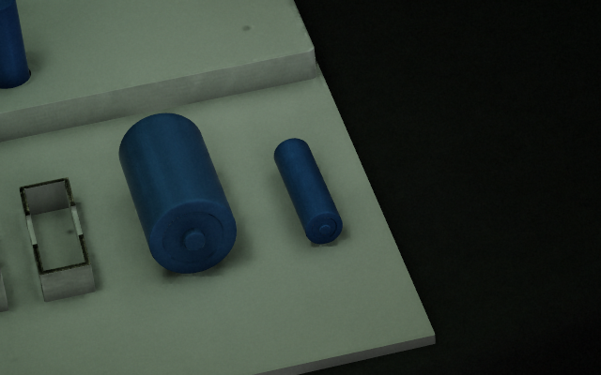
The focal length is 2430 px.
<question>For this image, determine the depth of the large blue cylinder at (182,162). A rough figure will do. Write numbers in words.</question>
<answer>Thirty-five inches.</answer>
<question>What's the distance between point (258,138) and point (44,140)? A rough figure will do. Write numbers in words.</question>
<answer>Three inches.</answer>
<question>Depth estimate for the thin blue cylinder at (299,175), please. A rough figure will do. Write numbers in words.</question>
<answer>Thirty-five inches.</answer>
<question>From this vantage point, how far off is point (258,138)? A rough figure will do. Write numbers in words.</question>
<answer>Thirty-seven inches.</answer>
